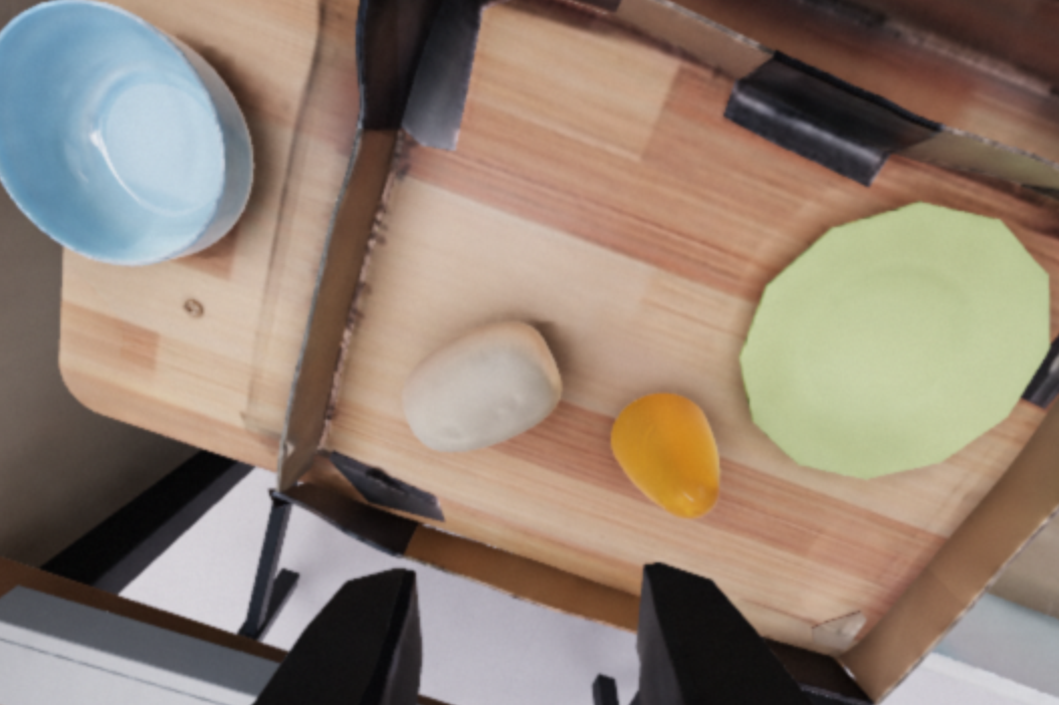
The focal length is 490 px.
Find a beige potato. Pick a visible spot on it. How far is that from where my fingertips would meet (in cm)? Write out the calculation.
Where the fingertips would meet: at (524, 599), depth ~ 8.9 cm
Beige potato: at (441, 400), depth ~ 15.3 cm
Ahead = object depth - fingertip depth = 15.3 - 8.9 = 6.4 cm
Right of the fingertips ~ -2.3 cm
Down from the fingertips ~ -3.2 cm
Total distance = sqrt(ahead**2 + right**2 + down**2) = sqrt(6.4**2 + (-2.3)**2 + (-3.2)**2) = 7.5 cm
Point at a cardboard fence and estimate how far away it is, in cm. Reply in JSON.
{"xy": [398, 5], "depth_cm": 14.1}
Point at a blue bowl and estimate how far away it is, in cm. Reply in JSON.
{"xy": [165, 133], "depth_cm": 16.6}
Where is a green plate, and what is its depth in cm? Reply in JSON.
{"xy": [849, 344], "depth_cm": 17.3}
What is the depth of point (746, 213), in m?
0.164
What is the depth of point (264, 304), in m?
0.187
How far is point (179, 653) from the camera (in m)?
0.243
